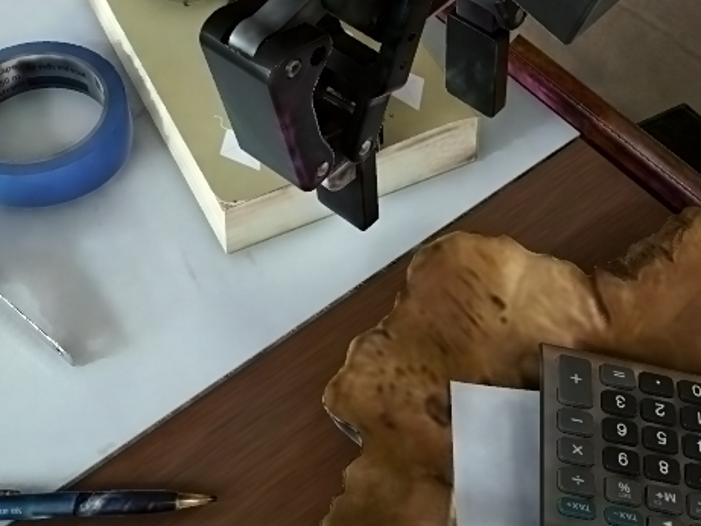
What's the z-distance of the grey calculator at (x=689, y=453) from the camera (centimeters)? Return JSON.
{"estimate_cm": 57.3}
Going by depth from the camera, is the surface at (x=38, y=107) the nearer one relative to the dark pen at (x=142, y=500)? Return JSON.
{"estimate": false}
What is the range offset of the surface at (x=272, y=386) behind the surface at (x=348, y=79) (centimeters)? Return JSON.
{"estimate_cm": 23.7}
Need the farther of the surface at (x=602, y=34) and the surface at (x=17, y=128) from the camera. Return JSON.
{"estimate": "surface at (x=602, y=34)"}
